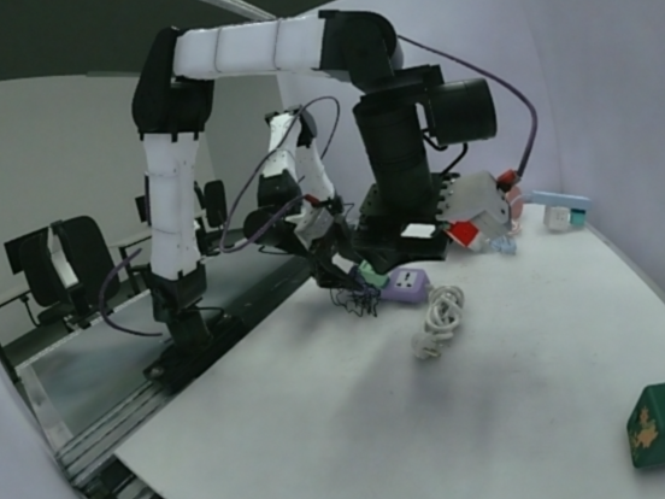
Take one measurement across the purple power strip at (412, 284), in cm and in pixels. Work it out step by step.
True size ≈ 7.6 cm
Endpoints: (389, 282), (432, 287)
Size in pixels = √((432 - 389)² + (287 - 282)²) = 43 px
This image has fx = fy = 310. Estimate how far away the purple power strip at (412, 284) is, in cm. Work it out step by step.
Depth = focal length · true size / size in pixels = 310 · 7.6 / 43 = 54.8 cm
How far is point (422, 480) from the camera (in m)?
0.194
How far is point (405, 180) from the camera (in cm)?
27.1
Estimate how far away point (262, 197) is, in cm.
57.3
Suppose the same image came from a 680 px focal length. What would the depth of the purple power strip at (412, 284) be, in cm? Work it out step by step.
Depth = focal length · true size / size in pixels = 680 · 7.6 / 43 = 120.2 cm
